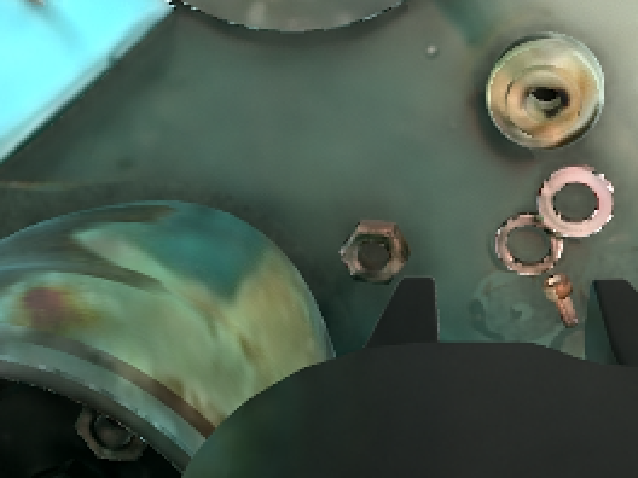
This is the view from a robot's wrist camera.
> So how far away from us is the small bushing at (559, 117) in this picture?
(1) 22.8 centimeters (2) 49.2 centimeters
(1)
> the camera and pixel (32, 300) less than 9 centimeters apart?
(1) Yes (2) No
(2)
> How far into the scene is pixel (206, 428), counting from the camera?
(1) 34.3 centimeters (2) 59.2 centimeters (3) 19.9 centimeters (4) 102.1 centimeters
(3)
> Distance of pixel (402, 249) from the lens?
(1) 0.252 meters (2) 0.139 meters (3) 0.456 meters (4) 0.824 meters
(1)
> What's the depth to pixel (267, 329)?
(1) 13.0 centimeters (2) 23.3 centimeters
(2)
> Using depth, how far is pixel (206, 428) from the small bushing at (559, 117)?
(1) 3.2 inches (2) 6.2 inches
(1)
